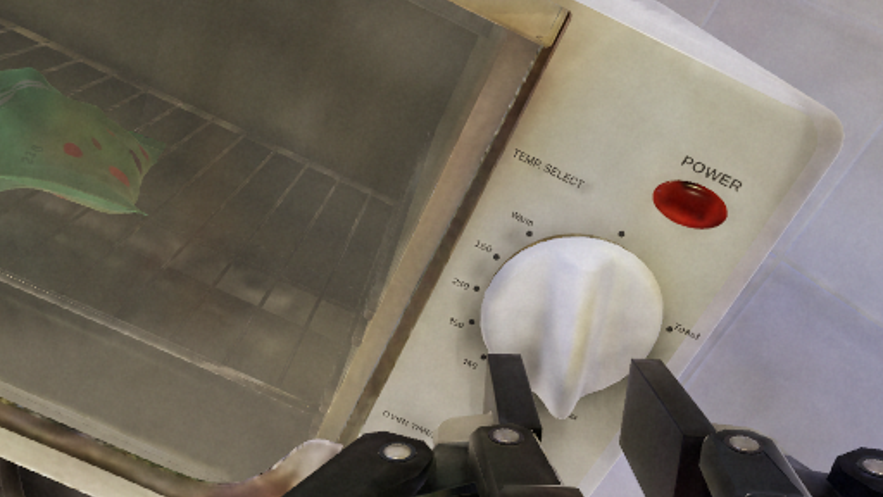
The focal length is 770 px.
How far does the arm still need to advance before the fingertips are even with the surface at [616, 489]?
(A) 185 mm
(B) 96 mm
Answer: (A)
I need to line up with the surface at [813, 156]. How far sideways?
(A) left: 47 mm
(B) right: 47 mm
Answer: (B)
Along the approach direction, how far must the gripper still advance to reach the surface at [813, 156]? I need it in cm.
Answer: 0.8 cm
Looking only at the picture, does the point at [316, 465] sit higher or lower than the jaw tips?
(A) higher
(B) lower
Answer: (B)
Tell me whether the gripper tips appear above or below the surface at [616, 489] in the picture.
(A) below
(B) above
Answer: (B)
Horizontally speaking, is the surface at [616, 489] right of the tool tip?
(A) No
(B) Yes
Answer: (B)
